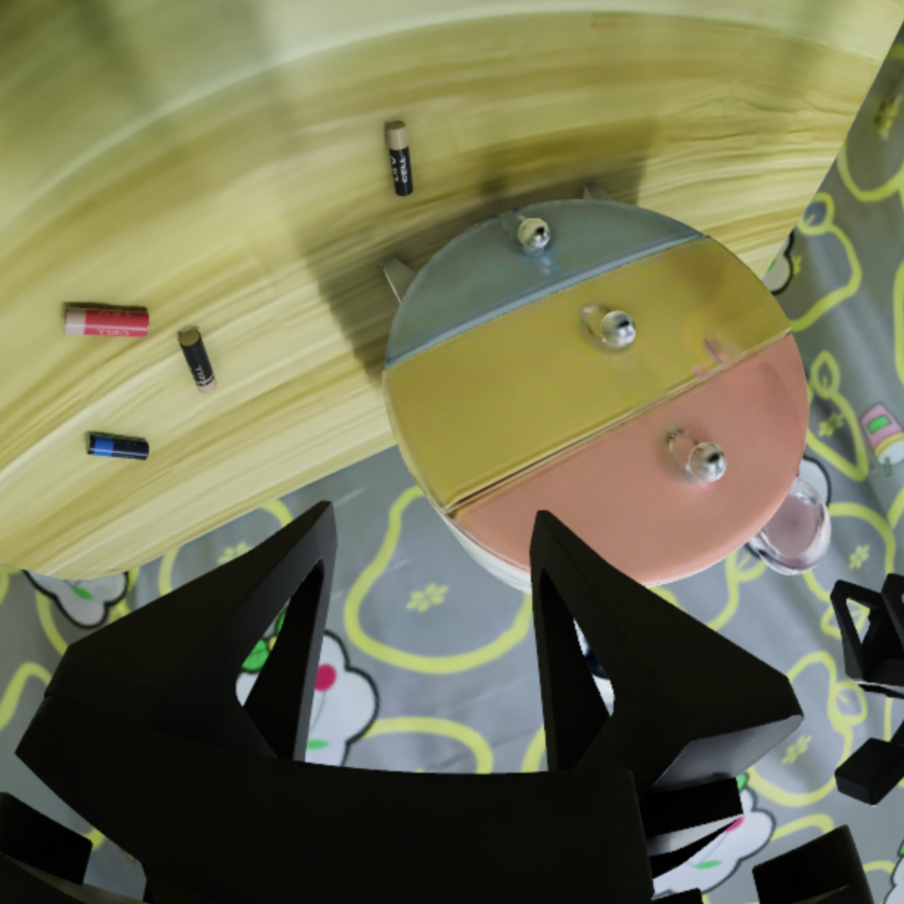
whats the distance gripper tips -> the red battery at (129, 322)

About 0.213 m.

Do you know how far the fingertips are from the point at (774, 56)?

0.403 m in a straight line.

Give the distance from the end effector fingertips to the rounded drawer box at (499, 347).

About 0.137 m straight-line.

Estimate depth: the point at (659, 248).

0.246 m, roughly.

Tell me whether the point at (659, 248) is left or right of the end effector.

That's right.

Gripper needs to go left or right to reach the point at (149, 121)?

I'm going with left.

The point at (149, 121): still ahead of the fingertips after they advance 0.06 m in the direction they face?

yes

